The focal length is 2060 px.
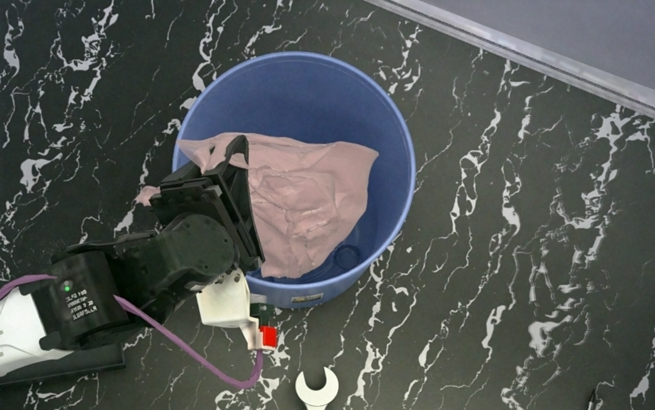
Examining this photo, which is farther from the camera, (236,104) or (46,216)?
(46,216)

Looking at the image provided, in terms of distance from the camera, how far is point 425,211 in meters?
2.35

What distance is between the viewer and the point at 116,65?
238.6 centimetres

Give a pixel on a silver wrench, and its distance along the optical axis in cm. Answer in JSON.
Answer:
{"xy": [327, 393], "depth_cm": 226.5}

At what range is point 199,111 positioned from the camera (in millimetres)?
2117

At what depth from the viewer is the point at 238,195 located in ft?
6.32

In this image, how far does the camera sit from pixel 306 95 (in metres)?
2.21

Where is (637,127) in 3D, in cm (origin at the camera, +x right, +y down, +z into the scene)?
(35.9, -9.0, 238.6)

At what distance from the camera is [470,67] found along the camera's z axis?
2.40 metres

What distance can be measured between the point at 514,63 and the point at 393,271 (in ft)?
0.94

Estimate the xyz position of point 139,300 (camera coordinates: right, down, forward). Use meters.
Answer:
(-0.163, 0.082, 1.787)

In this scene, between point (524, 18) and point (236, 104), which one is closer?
point (236, 104)

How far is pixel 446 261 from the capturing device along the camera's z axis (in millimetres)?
2340

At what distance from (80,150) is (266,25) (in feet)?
0.85

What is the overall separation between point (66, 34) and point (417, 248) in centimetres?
47.8

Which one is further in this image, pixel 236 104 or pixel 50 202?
pixel 50 202

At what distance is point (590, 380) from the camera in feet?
7.58

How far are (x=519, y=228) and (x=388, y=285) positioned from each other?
164mm

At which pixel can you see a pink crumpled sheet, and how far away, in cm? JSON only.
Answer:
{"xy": [295, 207], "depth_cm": 198.8}
